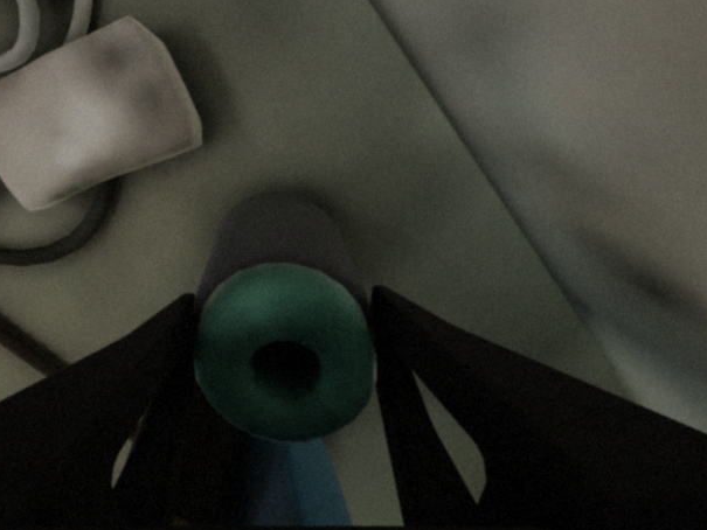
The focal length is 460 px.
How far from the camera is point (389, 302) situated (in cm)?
10.4

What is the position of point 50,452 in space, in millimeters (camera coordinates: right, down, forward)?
(-33, 20, 45)

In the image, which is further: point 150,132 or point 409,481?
point 150,132

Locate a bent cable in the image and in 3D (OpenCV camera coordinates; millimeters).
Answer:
(27, 32), at (-117, -84, 145)

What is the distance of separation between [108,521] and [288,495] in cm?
9.6

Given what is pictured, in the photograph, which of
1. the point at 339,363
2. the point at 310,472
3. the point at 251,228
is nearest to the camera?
the point at 339,363

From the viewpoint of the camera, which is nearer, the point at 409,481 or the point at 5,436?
the point at 5,436

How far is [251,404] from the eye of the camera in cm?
9.4

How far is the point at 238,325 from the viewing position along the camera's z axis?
89 mm

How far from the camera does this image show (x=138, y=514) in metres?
0.086

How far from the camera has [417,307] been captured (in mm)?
101

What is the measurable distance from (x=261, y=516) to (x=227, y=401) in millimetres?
72

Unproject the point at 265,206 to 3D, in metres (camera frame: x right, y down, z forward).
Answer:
(-0.031, -0.020, 0.153)

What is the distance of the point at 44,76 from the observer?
0.137m

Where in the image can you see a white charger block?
[75,97]

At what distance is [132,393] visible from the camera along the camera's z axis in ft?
0.218

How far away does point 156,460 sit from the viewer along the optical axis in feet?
0.302

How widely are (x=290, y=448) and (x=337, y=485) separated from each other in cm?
3.6

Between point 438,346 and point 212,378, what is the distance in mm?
45
